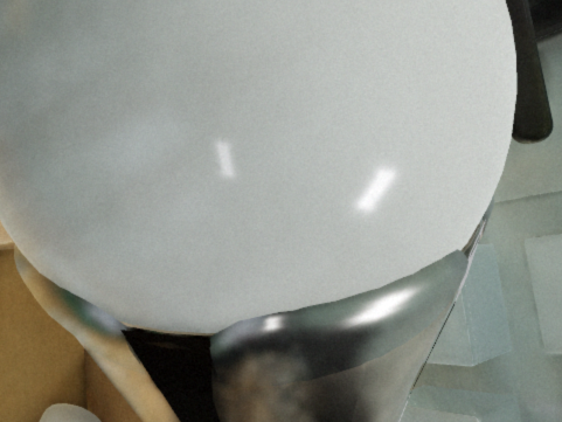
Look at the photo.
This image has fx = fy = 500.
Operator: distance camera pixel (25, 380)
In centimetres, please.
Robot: 40.5 centimetres
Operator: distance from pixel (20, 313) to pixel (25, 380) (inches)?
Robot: 2.1 inches
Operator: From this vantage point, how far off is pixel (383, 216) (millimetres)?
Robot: 37 millimetres
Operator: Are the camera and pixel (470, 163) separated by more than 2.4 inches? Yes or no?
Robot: No
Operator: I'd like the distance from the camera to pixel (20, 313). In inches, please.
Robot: 16.1 inches
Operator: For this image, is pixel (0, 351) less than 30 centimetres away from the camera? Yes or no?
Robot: No
